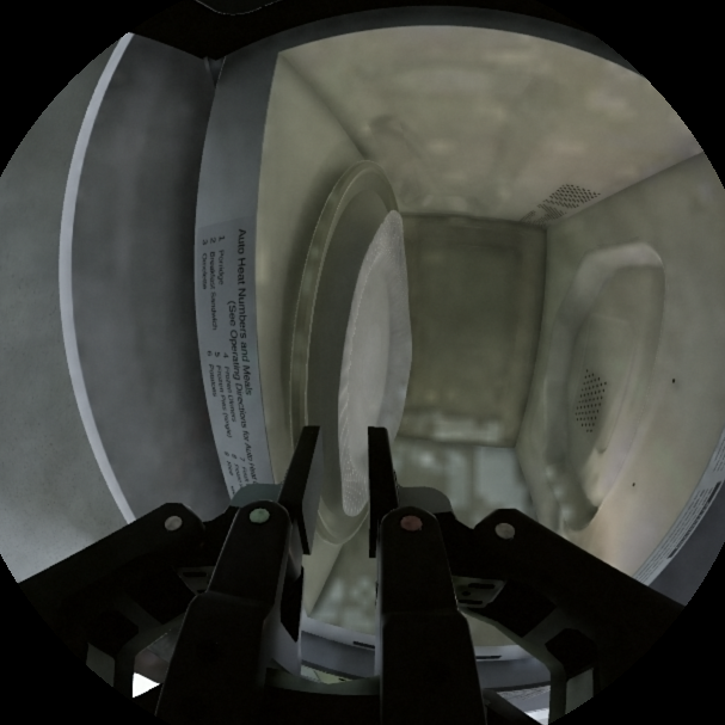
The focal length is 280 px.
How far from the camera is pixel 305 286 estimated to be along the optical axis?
0.089 m

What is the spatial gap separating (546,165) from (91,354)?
10.06 inches

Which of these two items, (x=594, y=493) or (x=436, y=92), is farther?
(x=594, y=493)

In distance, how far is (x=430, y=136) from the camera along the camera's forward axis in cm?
13.8

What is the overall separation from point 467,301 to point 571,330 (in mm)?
144

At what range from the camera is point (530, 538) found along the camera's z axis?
0.126 ft

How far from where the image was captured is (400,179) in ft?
0.686

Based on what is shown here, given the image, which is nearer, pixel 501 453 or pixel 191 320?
pixel 191 320

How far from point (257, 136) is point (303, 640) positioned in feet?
1.027

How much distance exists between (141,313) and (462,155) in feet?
0.724

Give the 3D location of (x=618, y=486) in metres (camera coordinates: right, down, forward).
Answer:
(0.166, 0.080, 0.114)

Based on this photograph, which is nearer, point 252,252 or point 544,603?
point 544,603

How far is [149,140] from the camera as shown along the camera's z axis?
0.059 meters

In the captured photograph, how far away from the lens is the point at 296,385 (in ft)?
0.292

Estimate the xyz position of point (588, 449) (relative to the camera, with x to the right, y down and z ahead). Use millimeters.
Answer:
(208, 79, 190)

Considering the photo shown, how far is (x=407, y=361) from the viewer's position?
31.3cm

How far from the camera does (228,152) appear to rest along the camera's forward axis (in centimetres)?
7.0

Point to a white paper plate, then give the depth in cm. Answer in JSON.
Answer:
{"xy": [381, 344], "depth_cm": 24.3}
